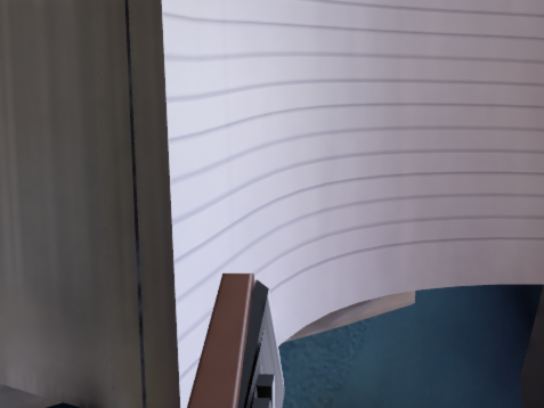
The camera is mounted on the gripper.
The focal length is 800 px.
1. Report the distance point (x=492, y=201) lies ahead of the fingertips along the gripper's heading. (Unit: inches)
Around 5.2in forward.
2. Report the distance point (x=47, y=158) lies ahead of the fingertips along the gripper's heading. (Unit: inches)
Around 2.6in forward.
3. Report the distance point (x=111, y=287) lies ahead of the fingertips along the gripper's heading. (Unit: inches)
Around 1.6in forward.
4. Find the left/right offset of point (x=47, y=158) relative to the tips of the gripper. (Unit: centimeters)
Close to 7.8cm to the left.
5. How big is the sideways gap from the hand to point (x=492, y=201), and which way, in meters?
About 0.039m to the right, I think.
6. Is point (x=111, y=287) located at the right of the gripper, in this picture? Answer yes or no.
No
